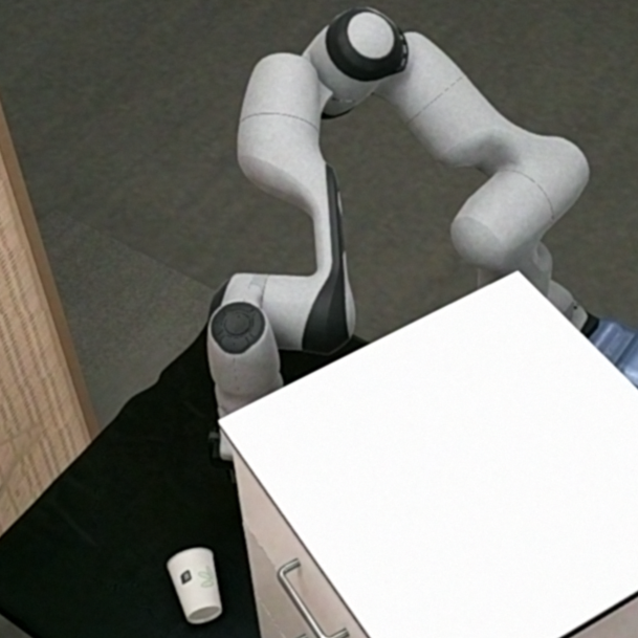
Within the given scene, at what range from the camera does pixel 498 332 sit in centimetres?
148.9

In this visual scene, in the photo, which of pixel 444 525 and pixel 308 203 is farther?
pixel 308 203

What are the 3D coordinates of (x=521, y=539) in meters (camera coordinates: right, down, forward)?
(0.198, 0.216, 1.311)

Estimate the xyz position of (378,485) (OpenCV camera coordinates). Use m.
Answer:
(0.061, 0.170, 1.361)

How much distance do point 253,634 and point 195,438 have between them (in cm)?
35.7

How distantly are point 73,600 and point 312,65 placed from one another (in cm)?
83.9

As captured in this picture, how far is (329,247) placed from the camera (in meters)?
1.726

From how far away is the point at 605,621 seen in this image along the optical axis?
4.236 feet

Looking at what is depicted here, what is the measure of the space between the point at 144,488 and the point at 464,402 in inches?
30.51

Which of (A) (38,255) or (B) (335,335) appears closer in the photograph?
(B) (335,335)

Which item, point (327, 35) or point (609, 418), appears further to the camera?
point (327, 35)

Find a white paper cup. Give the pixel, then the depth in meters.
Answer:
(185,577), 1.881 meters

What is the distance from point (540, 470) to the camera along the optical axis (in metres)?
1.363

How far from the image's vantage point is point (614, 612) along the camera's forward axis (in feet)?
4.173

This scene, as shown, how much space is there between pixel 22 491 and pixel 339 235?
1237mm

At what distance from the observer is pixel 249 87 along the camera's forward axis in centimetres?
181.1

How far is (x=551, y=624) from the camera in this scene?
1.249 metres

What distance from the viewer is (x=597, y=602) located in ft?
4.138
